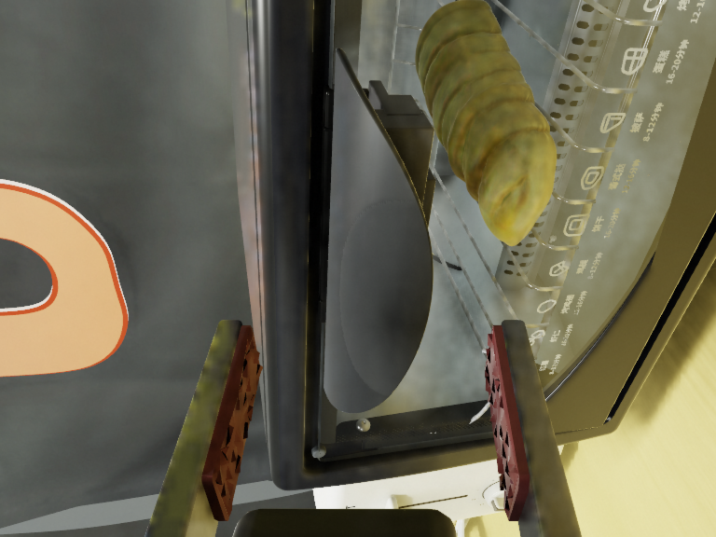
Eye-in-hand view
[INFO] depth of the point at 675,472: 11.6 in.
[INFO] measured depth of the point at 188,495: 4.3 in.
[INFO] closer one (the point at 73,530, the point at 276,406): The point at 276,406.
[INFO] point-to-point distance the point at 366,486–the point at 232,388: 10.1 in.
